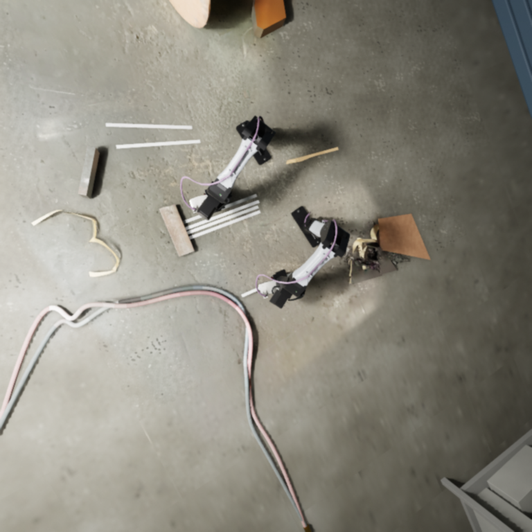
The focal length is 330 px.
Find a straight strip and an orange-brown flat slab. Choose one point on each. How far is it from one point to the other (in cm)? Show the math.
Straight strip: pixel (131, 146), depth ≈ 136.0 cm
Orange-brown flat slab: pixel (406, 241), depth ≈ 171.7 cm
Difference across the image ≈ 135.3 cm
Depth difference = 171.7 - 136.0 = 35.7 cm
Straight-line distance = √(difference across the image² + depth difference²) = √(135.3² + 35.7²) = 139.9 cm
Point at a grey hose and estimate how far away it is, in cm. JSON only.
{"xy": [32, 362], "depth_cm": 125.1}
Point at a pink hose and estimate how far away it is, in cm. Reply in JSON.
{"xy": [32, 330], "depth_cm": 124.9}
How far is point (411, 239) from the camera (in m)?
1.728
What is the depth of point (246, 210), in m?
1.492
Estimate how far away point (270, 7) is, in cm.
146.2
